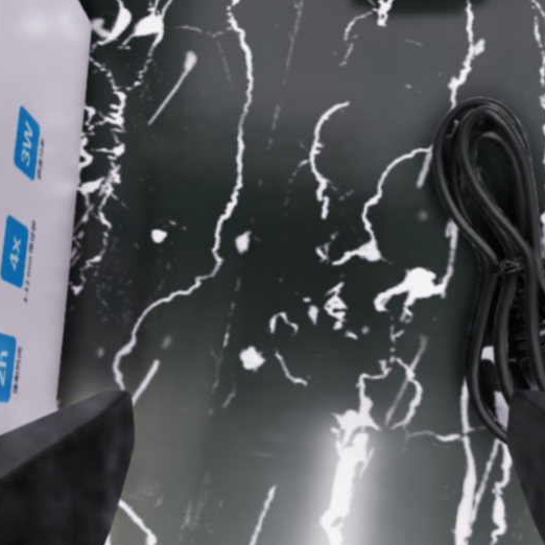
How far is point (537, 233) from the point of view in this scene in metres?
0.176

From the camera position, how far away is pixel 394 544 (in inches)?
6.87

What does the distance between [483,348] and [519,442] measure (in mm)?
91

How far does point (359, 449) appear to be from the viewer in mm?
180

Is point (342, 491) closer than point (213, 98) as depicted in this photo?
Yes

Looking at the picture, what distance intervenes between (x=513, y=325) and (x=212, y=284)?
0.092 meters

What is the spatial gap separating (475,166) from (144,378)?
12.0 centimetres

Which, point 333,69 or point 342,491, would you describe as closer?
point 342,491

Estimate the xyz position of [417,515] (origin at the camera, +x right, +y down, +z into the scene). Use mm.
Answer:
(42, 70, 176)

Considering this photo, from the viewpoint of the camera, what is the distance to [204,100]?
0.206 m

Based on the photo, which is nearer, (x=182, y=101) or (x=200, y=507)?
(x=200, y=507)

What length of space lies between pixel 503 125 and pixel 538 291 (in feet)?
0.171

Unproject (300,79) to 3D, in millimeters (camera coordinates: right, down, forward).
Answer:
(9, -64, 206)

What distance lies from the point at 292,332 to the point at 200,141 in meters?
0.070

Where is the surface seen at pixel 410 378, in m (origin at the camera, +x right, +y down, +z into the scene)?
(0.042, 0.032, 0.184)

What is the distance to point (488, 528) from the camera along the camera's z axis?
17.4 cm

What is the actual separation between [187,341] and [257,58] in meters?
0.097

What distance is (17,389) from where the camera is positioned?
0.533 ft

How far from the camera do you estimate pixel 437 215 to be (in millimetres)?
193

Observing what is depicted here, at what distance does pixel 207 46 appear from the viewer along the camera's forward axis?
210 mm

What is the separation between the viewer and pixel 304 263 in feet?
0.632
